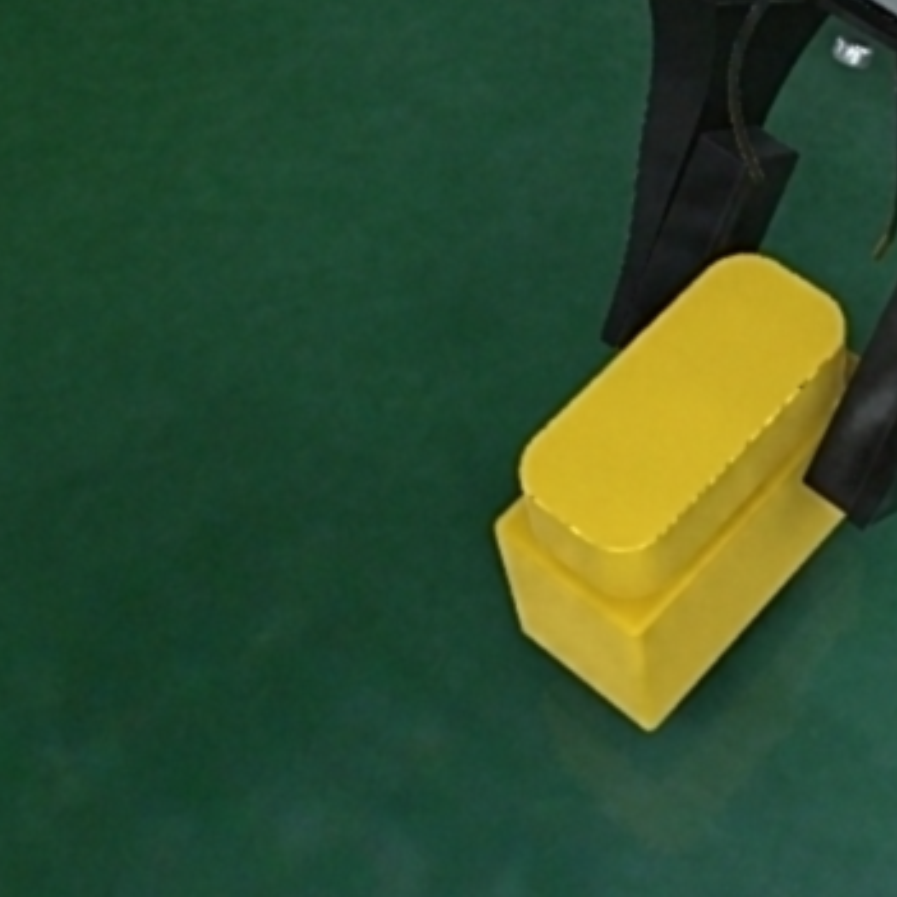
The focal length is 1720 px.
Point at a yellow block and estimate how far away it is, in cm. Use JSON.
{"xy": [711, 394], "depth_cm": 27.1}
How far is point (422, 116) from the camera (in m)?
0.400
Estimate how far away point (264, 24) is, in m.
0.420
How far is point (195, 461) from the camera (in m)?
0.348
